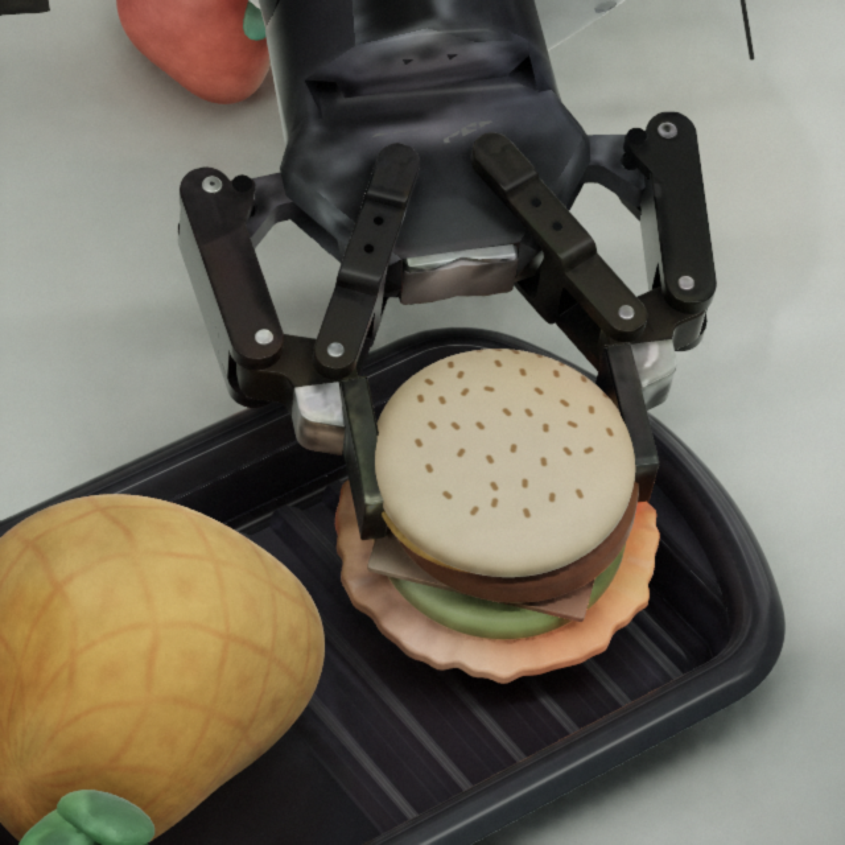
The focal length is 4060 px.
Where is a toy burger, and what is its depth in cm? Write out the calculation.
Position in the image: (522, 432)
Edge pixels: (434, 363), (543, 673)
Apparent size = sqrt((543 - 434)^2 + (673 - 363)^2) = 329 px
True size ≈ 8.5 cm
Depth = focal length * true size / apparent size = 4060 * 8.5 / 329 = 104.9 cm
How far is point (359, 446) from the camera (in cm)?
104.1
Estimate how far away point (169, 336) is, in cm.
116.0
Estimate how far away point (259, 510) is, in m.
1.110
